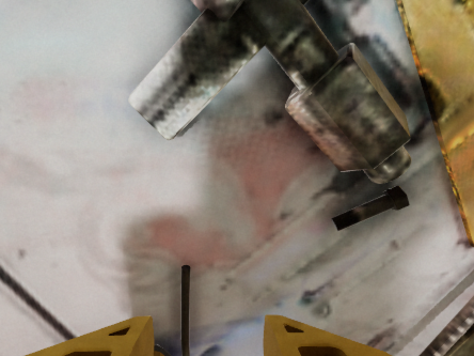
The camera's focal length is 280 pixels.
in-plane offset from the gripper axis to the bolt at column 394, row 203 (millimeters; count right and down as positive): +69, -31
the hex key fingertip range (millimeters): 27
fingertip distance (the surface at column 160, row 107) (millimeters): 70
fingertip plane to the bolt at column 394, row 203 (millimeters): 25
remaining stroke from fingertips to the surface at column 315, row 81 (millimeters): 13
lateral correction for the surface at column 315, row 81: right
